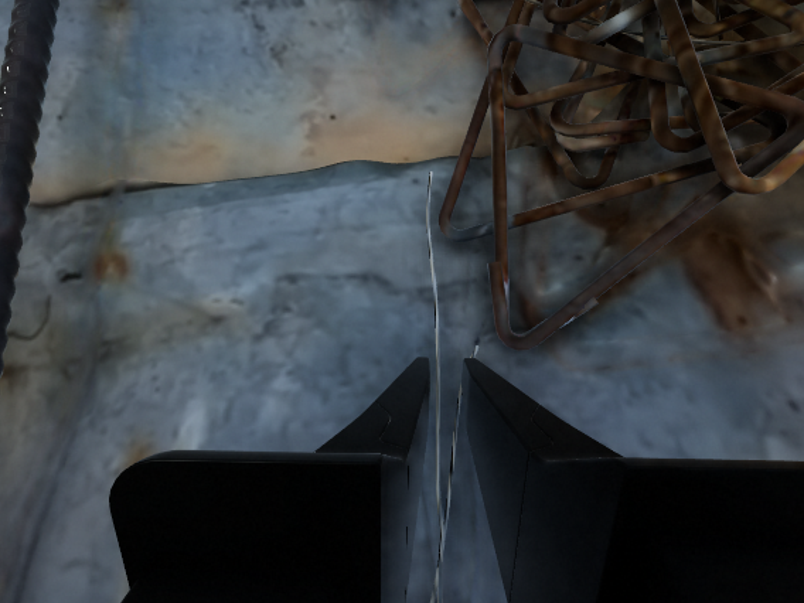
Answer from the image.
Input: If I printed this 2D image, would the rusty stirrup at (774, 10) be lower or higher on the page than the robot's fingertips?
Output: higher
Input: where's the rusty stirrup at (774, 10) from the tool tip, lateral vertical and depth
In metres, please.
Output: 0.127 meters to the right, then 0.124 meters up, then 0.050 meters forward
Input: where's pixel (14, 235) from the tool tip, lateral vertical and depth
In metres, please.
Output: 0.151 meters to the left, then 0.042 meters up, then 0.021 meters forward
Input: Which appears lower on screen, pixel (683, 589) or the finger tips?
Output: pixel (683, 589)
